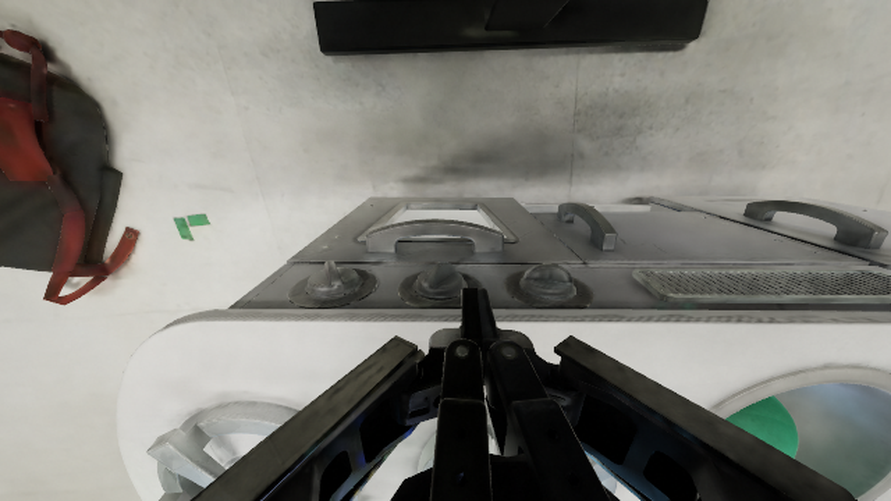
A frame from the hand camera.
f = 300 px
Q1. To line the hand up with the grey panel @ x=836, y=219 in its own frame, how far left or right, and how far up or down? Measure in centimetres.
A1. 37.7 to the right, then 1.4 down

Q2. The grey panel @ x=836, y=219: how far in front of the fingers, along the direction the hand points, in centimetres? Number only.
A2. 16.4

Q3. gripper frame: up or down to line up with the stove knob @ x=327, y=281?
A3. down

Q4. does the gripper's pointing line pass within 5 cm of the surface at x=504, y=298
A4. yes

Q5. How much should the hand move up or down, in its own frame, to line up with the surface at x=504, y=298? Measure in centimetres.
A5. 2.9 down

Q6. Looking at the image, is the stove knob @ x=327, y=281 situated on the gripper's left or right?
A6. left

